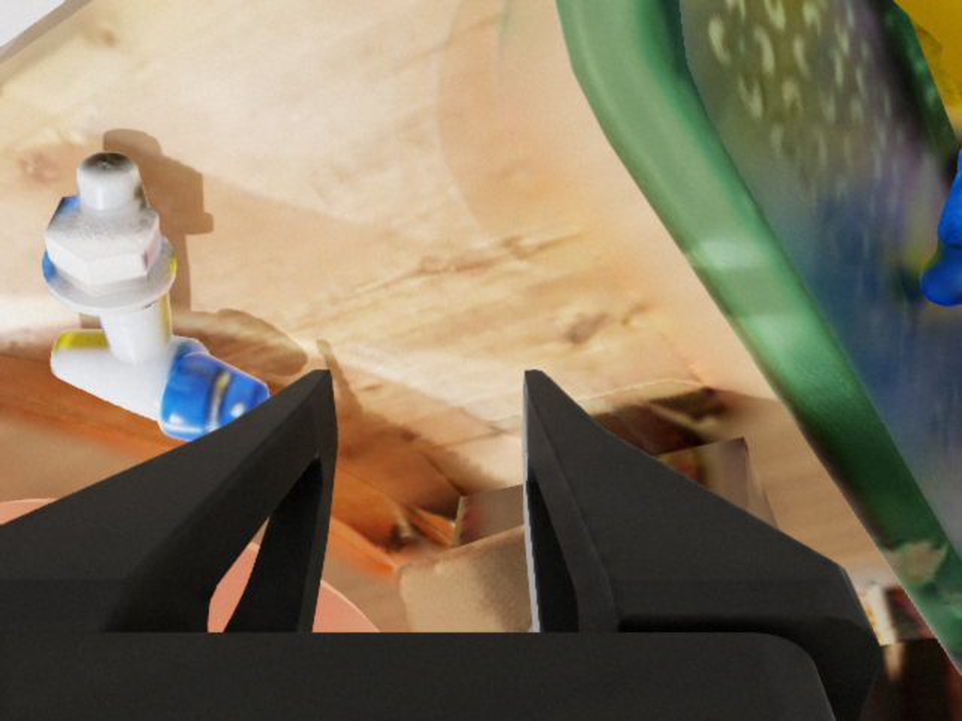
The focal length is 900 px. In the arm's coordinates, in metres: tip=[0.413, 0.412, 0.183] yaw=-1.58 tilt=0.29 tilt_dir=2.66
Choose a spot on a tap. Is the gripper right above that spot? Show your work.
Tap: at (178, 388)
Spot straight below the gripper: (506, 58)
Offset right in the image ≈ -0.098 m
Offset up in the image ≈ -0.105 m
Image right, in the arm's axes = (cos(yaw), sin(yaw)) = (cos(-1.58), sin(-1.58)) = (-0.009, -1.000)
Image up, in the arm's axes = (-sin(yaw), cos(yaw)) = (1.000, -0.009)
Move = offset right * image right + offset up * image up = -0.098 * (-0.009, -1.000) + (-0.105) * (1.000, -0.009) = (-0.104, 0.099) m
Goal = tip + move = (0.413, 0.412) + (-0.104, 0.099) = (0.309, 0.511) m
Length of the move = sqrt((-0.104)^2 + 0.099^2) = 0.144 m
Lined up (within 0.02 m)? 0.144 >= 0.02, so no
